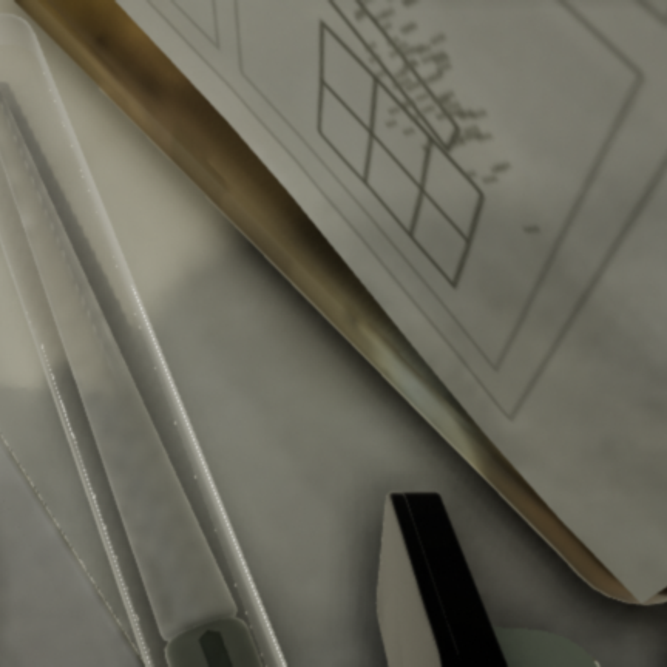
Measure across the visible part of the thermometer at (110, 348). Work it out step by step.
Real span ≈ 1.8 cm
Endpoints: (45, 375), (154, 331)
Apparent span = sqrt((154 - 45)^2 + (375 - 331)^2) = 118 px
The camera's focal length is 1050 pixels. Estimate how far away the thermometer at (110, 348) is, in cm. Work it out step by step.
Distance = focal length * real span / apparent span = 1050 * 1.8 / 118 = 16.0 cm
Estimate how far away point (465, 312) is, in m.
0.137
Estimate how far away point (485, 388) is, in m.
0.143
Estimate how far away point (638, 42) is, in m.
0.085
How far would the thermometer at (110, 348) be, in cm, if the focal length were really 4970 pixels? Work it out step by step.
Distance = focal length * real span / apparent span = 4970 * 1.8 / 118 = 75.8 cm
